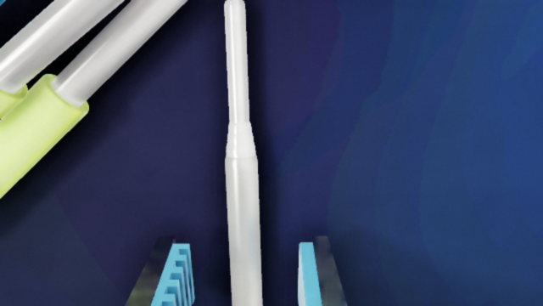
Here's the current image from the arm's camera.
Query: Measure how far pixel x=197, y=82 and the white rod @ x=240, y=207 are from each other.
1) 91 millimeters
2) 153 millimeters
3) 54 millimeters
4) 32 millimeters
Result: 4
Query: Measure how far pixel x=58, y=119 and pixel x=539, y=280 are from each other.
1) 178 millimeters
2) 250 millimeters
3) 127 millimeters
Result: 3
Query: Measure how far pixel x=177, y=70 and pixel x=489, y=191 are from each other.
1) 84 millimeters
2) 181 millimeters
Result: 1
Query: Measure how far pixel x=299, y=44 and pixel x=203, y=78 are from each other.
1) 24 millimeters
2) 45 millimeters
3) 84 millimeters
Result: 1
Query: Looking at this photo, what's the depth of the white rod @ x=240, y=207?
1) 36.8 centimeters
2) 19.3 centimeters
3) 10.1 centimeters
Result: 3
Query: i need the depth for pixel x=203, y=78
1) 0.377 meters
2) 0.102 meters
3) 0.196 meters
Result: 2
